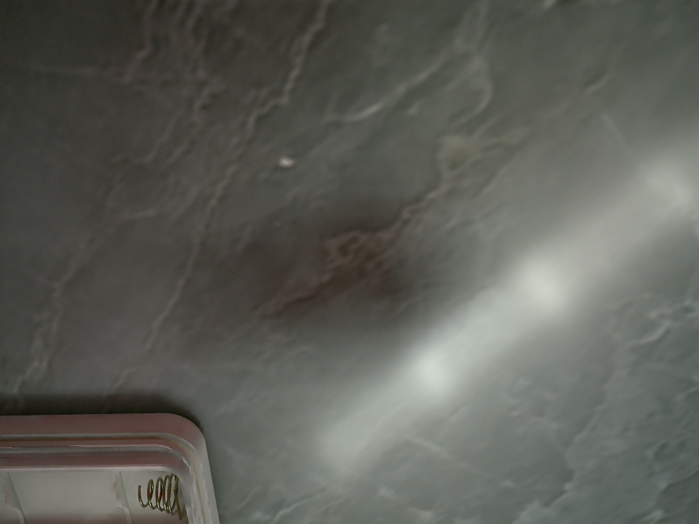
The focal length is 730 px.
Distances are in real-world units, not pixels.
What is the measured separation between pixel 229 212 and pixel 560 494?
87 millimetres

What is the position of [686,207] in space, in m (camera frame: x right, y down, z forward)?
(0.052, -0.009, 0.113)

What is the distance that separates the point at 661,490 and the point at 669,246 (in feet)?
0.183

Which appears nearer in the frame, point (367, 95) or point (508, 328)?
point (367, 95)

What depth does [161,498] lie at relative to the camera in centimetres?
13.2

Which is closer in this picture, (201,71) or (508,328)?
(201,71)

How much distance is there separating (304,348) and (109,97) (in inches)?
2.06

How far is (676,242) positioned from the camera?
0.116m

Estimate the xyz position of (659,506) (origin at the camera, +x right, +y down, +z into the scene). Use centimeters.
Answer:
(6.2, 4.9, 14.6)

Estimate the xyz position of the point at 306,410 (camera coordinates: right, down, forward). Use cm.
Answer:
(-0.8, 2.7, 13.5)

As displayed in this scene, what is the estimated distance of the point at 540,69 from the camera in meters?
0.103

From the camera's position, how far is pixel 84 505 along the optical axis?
0.140 metres

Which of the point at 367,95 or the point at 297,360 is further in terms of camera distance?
the point at 297,360

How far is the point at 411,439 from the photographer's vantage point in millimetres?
138

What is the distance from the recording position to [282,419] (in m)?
0.136

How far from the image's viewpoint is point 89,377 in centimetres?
13.1

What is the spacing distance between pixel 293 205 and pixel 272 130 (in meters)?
0.012

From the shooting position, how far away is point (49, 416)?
13.3 centimetres

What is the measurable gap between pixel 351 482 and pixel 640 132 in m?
0.084

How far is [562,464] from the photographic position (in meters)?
0.141

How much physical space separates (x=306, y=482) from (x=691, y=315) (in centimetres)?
7.8
